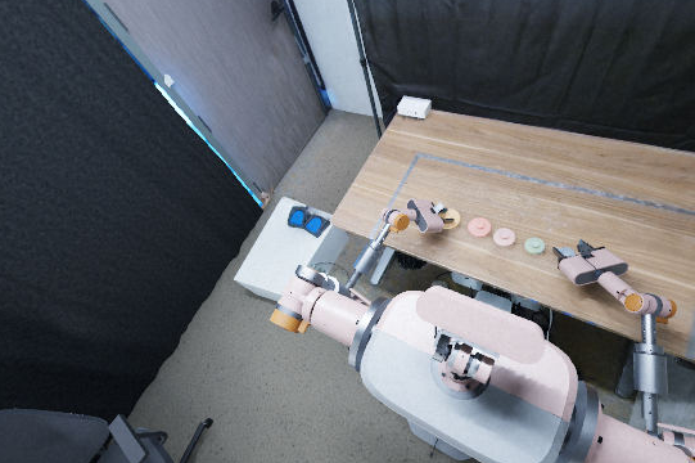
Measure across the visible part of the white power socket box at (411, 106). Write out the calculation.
Actual size ≈ 15.4 cm
Endpoints: (398, 104), (430, 109)
Apparent size = sqrt((430 - 398)^2 + (109 - 104)^2) = 32 px
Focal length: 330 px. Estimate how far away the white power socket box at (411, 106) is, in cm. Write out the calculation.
Distance = focal length * actual size / apparent size = 330 * 15.4 / 32 = 158.8 cm
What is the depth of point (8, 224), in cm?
142.4
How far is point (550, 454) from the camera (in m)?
0.459
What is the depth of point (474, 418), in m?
0.499
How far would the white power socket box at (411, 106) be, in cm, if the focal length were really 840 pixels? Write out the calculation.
Distance = focal length * actual size / apparent size = 840 * 15.4 / 32 = 404.2 cm
